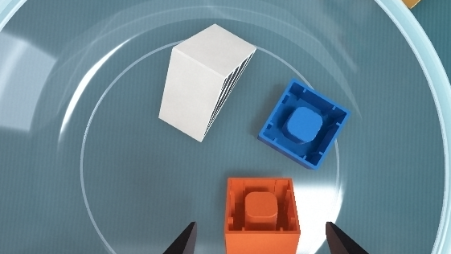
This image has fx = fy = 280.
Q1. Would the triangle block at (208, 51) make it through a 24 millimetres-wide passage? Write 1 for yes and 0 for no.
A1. 0

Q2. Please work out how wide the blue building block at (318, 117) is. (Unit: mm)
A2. 32

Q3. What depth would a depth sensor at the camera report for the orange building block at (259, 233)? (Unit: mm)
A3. 116

